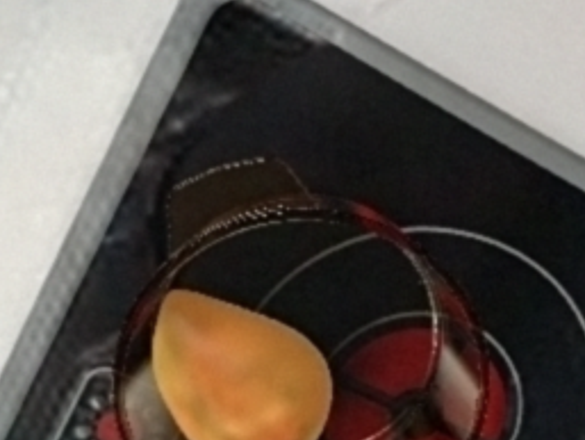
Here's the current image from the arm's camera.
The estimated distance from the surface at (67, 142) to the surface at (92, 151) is 0.6 centimetres.
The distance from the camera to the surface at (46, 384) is 22.9 centimetres.
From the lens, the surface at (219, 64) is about 21.1 centimetres away.
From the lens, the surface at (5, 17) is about 21.2 centimetres away.
